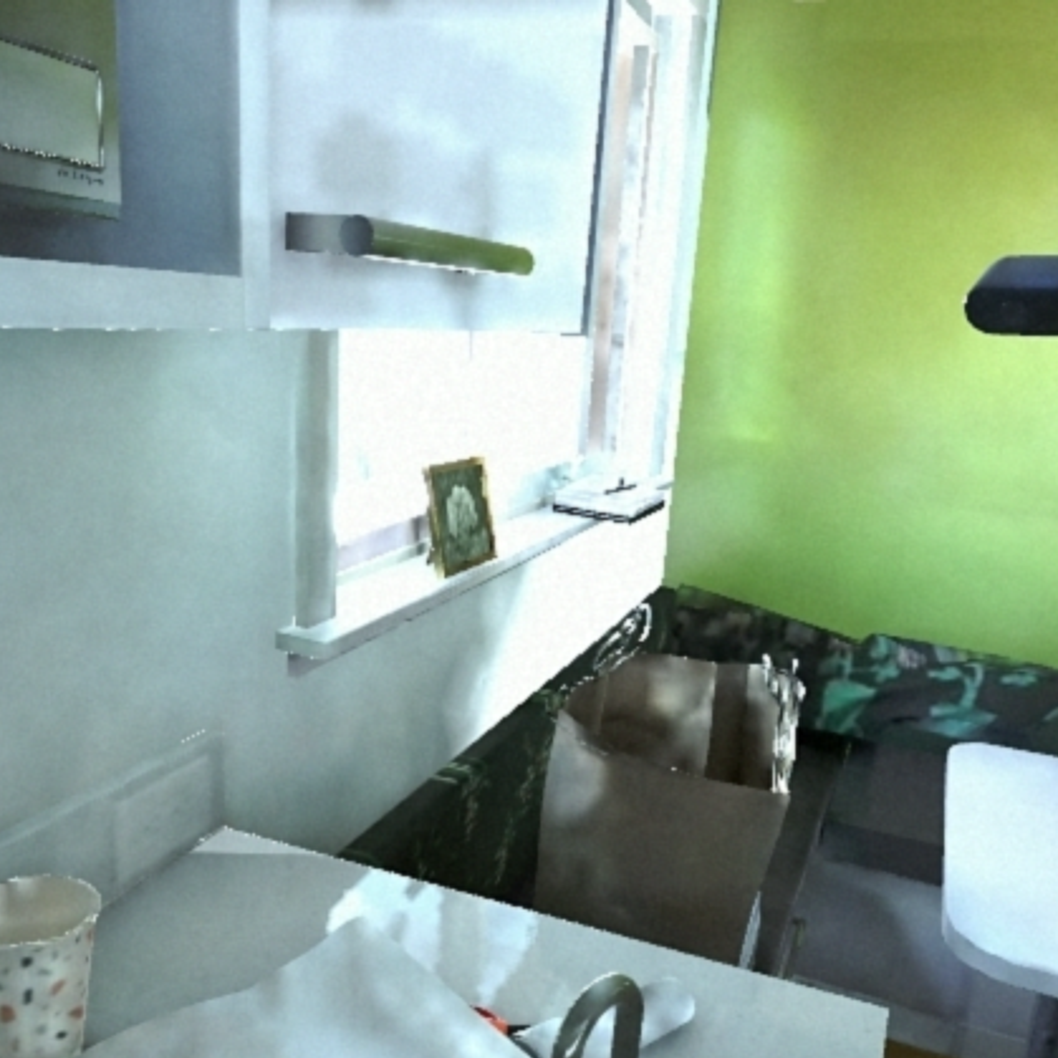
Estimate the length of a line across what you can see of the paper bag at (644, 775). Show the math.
Physical size ≈ 23.2 cm
Endpoints: (550, 755), (787, 807)
Size in pixels = √((787 - 550)² + (807 - 755)²) = 243 px
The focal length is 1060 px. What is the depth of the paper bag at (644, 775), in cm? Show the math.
Distance from the camera = focal length × physical size / size in pixels = 1060 × 23.2 / 243 = 101.2 cm
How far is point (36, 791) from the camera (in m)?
0.845
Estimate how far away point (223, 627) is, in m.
1.041
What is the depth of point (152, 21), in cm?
37.6
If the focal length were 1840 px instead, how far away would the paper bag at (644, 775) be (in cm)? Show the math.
Distance from the camera = focal length × physical size / size in pixels = 1840 × 23.2 / 243 = 175.7 cm
